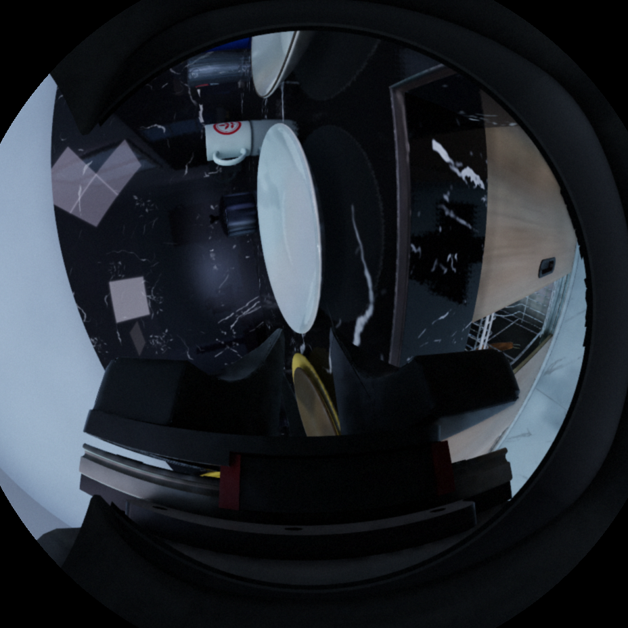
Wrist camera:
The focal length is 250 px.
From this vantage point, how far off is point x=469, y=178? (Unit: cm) 13.3 cm.
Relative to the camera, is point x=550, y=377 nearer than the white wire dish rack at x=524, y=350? No.
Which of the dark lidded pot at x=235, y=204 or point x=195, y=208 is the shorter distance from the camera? The dark lidded pot at x=235, y=204.
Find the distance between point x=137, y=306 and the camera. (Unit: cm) 60.5 cm.
